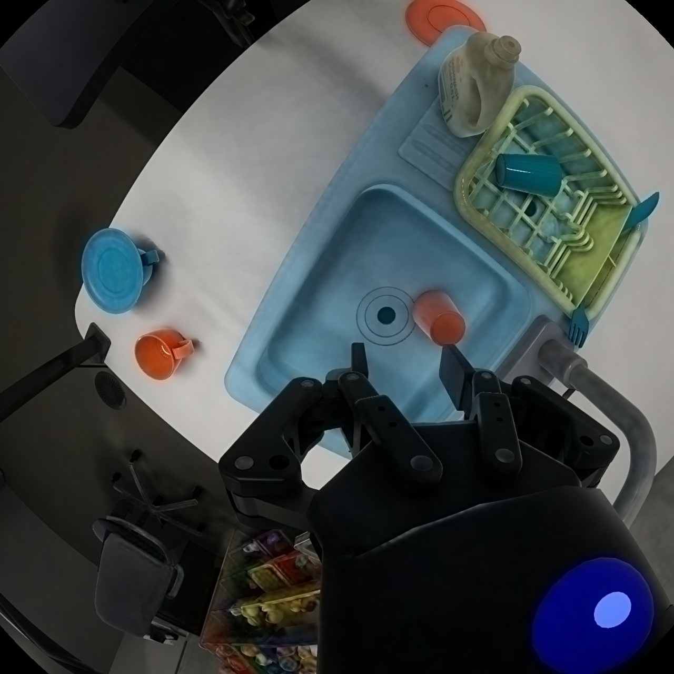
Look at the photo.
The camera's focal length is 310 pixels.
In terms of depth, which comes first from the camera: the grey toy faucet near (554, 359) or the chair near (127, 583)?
The grey toy faucet, I think.
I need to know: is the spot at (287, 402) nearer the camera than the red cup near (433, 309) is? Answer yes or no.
yes
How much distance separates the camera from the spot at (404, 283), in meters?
Maybe 0.276 meters.
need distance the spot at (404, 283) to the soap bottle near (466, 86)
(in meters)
Close to 0.181 meters.
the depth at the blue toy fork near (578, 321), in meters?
Its depth is about 0.204 meters.
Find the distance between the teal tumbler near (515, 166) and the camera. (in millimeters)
195 millimeters from the camera.
